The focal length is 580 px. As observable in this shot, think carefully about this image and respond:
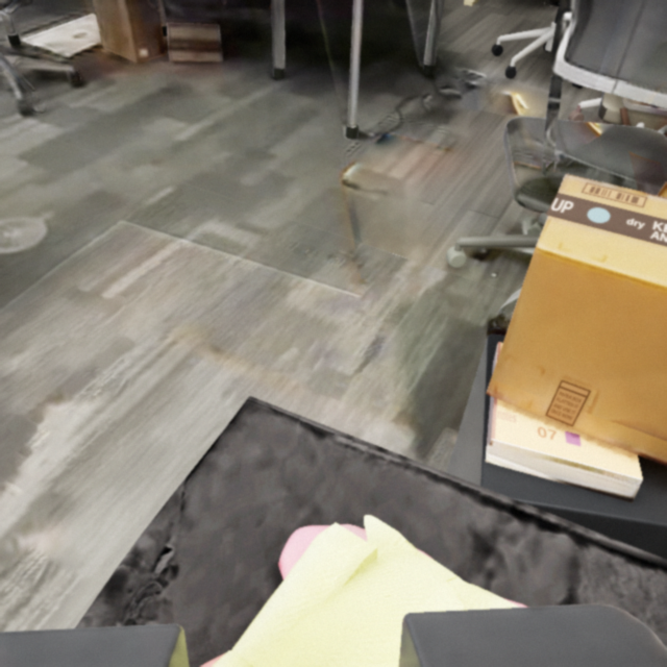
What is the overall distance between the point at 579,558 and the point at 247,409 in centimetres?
21.9

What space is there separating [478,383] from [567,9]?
0.870 m

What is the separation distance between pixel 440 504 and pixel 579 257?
1.415ft

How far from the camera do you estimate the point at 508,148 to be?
5.354ft

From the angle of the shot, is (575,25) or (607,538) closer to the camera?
(607,538)

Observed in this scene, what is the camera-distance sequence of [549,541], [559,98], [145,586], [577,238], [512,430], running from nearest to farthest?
1. [145,586]
2. [549,541]
3. [577,238]
4. [512,430]
5. [559,98]

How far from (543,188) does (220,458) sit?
1301 millimetres

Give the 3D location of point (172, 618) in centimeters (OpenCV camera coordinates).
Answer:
(-8.0, 14.2, 28.9)

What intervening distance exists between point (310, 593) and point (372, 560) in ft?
0.083

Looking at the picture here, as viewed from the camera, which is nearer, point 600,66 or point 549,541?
point 549,541

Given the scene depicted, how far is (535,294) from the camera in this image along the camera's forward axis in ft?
2.334

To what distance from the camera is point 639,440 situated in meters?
0.751

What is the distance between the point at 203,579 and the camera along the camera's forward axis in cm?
30.4

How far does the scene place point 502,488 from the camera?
0.791 meters

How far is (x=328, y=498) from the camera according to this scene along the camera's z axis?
1.122 ft

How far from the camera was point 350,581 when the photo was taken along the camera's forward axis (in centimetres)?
20.2

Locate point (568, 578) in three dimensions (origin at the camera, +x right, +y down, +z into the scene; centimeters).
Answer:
(12.7, 13.2, 31.2)

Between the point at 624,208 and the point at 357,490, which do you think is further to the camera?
the point at 624,208

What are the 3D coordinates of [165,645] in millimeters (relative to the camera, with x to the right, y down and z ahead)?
(-13, 24, 44)

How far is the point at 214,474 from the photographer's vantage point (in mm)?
350

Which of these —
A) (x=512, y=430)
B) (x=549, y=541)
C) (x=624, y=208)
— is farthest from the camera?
(x=512, y=430)

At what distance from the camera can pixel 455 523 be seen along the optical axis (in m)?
0.333

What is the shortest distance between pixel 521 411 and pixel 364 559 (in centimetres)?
68.3
